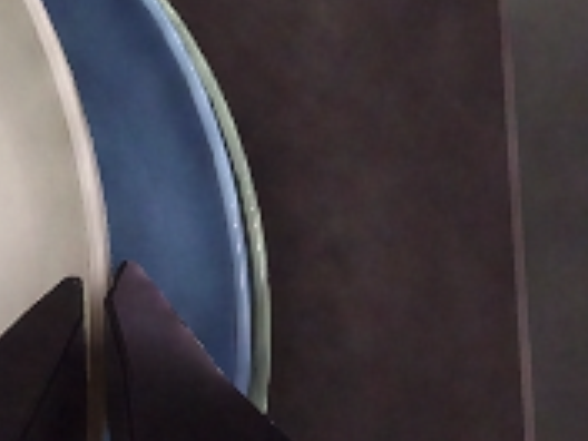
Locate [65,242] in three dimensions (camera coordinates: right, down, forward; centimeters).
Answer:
(-3.7, 0.3, 14.5)

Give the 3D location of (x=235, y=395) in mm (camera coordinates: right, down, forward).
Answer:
(-6, 17, 90)

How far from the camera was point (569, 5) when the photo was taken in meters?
0.911

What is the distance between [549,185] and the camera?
0.904 m

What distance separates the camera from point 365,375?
7.06 inches

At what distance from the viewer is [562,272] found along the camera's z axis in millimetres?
895

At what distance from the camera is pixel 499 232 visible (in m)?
0.174

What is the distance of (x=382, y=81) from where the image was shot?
0.599 ft

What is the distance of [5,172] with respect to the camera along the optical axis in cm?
15.1

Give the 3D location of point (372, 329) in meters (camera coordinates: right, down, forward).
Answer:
(0.014, 0.021, 0.180)

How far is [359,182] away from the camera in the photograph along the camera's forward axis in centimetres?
18.3

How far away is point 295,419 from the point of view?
183mm
